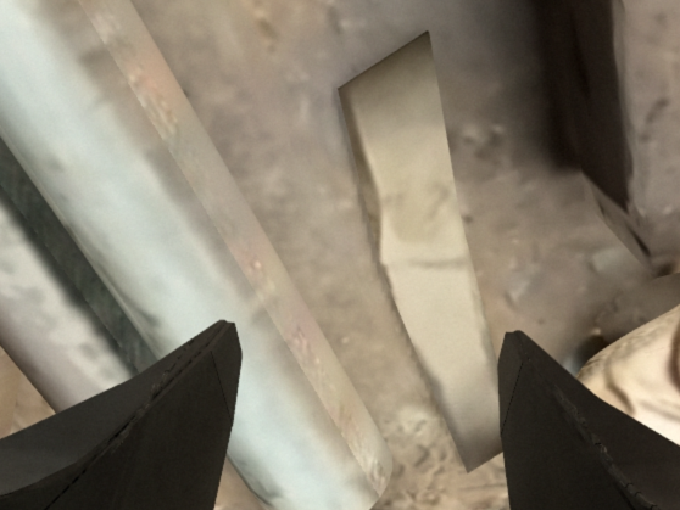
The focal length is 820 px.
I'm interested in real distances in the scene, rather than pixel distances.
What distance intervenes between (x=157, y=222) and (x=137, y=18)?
0.05 metres

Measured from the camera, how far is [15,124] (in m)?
0.20

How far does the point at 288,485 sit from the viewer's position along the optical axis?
24.9cm

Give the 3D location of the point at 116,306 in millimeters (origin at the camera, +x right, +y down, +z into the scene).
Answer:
(-65, 15, 238)

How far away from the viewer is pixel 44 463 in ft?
0.26

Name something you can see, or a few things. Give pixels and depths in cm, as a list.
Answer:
- beige-grey strip (407,200): 25.8 cm

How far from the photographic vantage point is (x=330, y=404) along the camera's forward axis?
9.76 inches

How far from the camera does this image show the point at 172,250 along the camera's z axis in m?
0.21

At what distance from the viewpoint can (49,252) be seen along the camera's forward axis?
223mm

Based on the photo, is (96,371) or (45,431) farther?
(96,371)

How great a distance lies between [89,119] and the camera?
0.647 ft

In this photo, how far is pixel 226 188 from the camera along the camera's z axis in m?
0.22

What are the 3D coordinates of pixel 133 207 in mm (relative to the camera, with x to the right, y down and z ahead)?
(-52, -12, 207)

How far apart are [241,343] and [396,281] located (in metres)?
0.07

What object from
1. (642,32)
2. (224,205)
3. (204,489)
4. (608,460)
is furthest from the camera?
(224,205)

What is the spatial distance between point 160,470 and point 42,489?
0.03 metres

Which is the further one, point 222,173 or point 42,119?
point 222,173

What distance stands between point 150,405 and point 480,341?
0.20 meters
